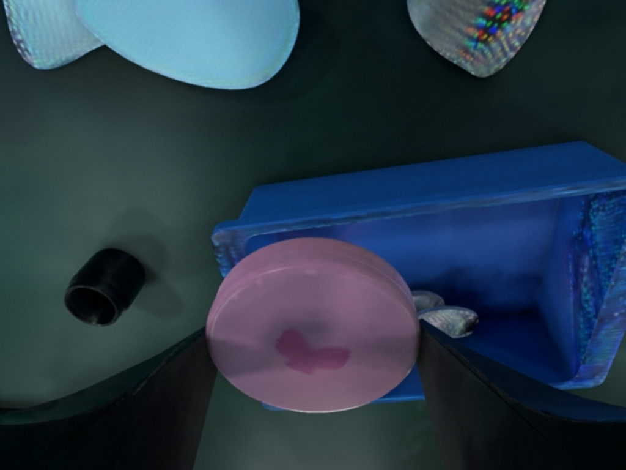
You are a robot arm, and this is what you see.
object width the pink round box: 7 cm
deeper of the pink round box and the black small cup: The black small cup
